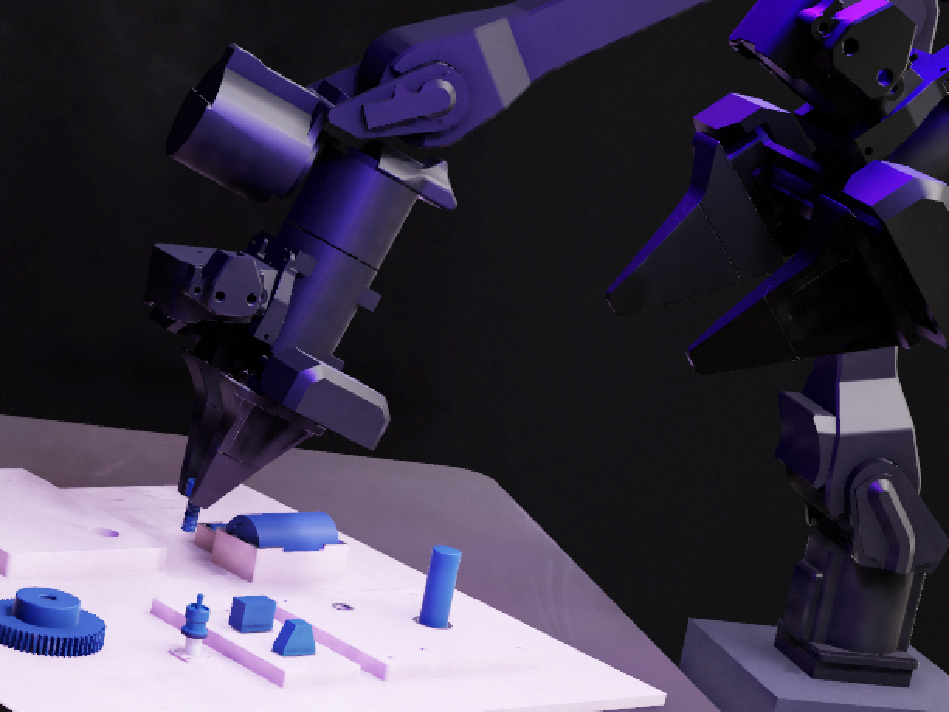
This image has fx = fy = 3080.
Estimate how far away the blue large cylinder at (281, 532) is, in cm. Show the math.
Actual size: about 6.3 cm
Edge pixels: (228, 532), (337, 532)
Size in pixels = 337 - 228 = 109 px
Distance from the camera = focal length * actual size / size in pixels = 3080 * 6.3 / 109 = 178.0 cm
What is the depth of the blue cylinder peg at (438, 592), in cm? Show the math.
Actual size: about 4.4 cm
Edge pixels: (432, 626), (447, 546)
Size in pixels = sqrt((447 - 432)^2 + (626 - 546)^2) = 81 px
Distance from the camera = focal length * actual size / size in pixels = 3080 * 4.4 / 81 = 167.3 cm
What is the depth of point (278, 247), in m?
1.632
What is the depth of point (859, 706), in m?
1.717
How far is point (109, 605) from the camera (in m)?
1.620
